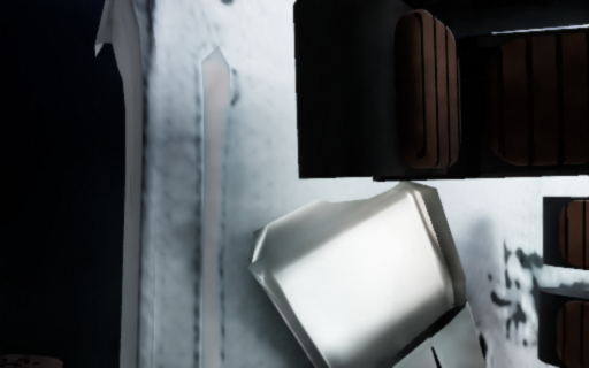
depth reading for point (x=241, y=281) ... 0.107 m
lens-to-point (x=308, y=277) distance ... 0.104 m
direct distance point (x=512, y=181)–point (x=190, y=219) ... 0.106 m
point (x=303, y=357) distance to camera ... 0.107 m
